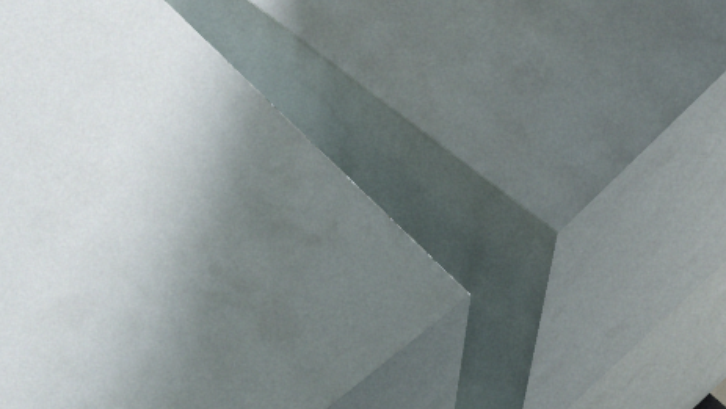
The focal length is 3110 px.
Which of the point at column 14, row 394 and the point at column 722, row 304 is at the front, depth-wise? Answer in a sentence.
Pretty sure it's the point at column 14, row 394.
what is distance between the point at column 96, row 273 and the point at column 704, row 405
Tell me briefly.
About 0.61 meters.
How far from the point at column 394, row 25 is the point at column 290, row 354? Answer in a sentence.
I'd say 0.22 meters.
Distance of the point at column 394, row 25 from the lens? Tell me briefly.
Roughly 1.62 meters.
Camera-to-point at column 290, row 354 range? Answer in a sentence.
The depth is 1.48 meters.
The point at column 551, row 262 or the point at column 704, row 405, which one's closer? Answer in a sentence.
The point at column 551, row 262 is nearer the lens.
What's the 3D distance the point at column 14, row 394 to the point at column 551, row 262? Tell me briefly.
Best guess: 0.29 meters.
